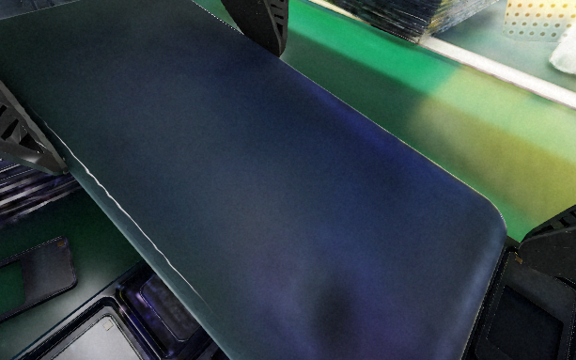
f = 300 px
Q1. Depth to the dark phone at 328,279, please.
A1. 0.068 metres.

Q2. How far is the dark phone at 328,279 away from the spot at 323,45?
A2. 0.562 metres.

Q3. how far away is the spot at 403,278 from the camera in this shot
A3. 0.073 metres.

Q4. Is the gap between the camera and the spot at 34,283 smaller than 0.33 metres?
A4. Yes.

